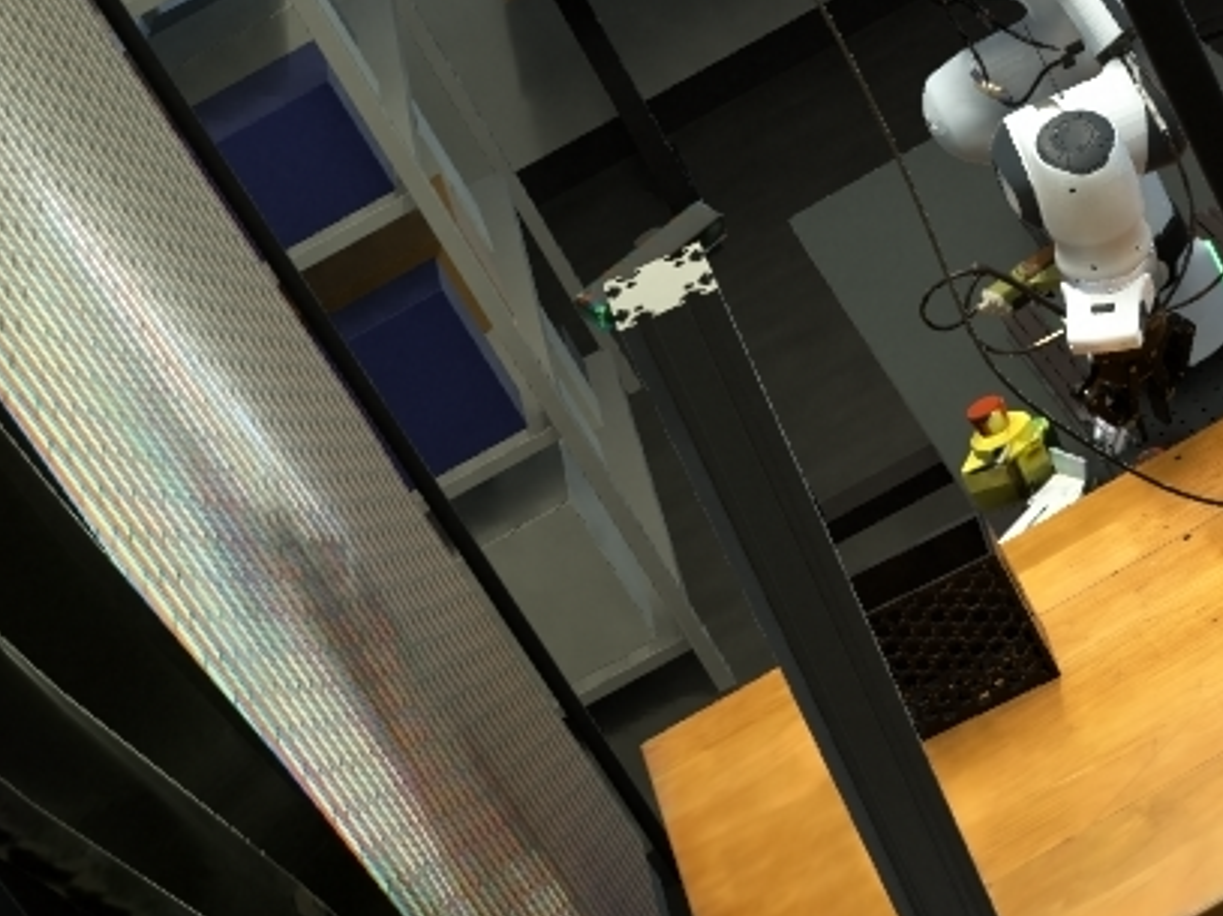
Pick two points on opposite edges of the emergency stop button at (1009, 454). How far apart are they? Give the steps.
True span: about 11.0 cm
Edges: (982, 400), (1030, 495)
Span in the image = sqrt((1030 - 982)^2 + (495 - 400)^2) = 106 px
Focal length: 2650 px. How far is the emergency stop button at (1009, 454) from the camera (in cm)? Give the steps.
Depth = focal length * true span / span in the image = 2650 * 11.0 / 106 = 275.0 cm
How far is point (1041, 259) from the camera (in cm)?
242.6
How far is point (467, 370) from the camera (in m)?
3.905
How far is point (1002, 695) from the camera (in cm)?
220.9
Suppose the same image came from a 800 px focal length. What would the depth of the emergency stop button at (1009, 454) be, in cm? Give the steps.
Depth = focal length * true span / span in the image = 800 * 11.0 / 106 = 83.0 cm
